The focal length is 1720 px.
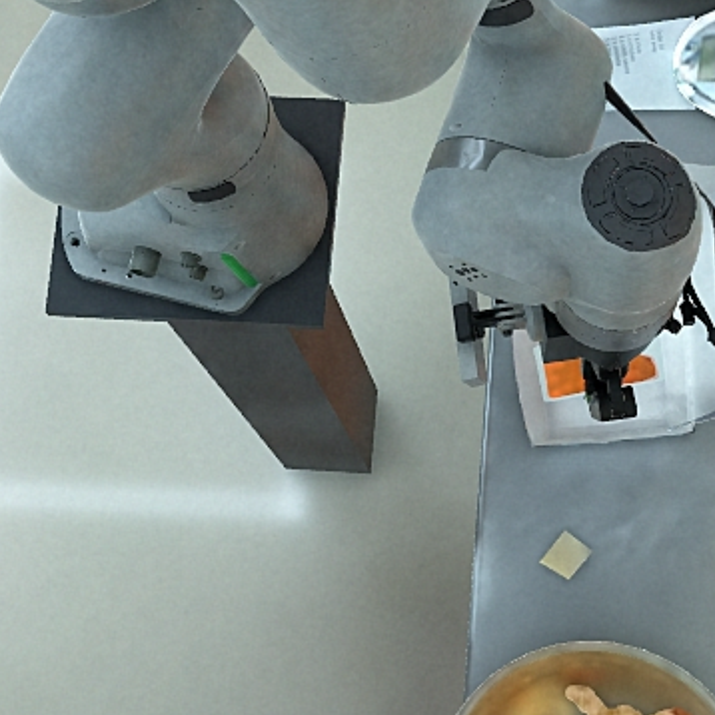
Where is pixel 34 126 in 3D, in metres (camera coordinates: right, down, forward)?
(-0.198, -0.141, 1.075)

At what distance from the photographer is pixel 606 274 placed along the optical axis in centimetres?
104.0

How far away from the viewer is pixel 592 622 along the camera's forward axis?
134.7 cm

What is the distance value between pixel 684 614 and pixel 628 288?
391mm

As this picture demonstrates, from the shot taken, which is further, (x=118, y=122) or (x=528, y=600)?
(x=528, y=600)

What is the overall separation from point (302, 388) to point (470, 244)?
780mm

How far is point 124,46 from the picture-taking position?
1.080m

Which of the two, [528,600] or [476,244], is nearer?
[476,244]

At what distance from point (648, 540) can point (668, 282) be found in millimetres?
363

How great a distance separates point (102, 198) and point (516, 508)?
0.457 m

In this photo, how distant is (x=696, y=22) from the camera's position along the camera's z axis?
1454 millimetres

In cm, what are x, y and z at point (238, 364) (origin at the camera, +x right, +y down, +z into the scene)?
(-12.0, 0.7, 174.8)

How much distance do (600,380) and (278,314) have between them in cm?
28.9

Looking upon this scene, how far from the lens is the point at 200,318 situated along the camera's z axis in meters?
1.436

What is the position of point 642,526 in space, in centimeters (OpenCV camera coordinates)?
(22.7, 13.4, 136.2)

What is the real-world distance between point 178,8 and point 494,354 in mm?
450

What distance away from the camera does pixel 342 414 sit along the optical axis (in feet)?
6.489

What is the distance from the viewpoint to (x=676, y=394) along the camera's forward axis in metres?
1.370

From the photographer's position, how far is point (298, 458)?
2.197m

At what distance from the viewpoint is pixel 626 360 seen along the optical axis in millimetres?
1220
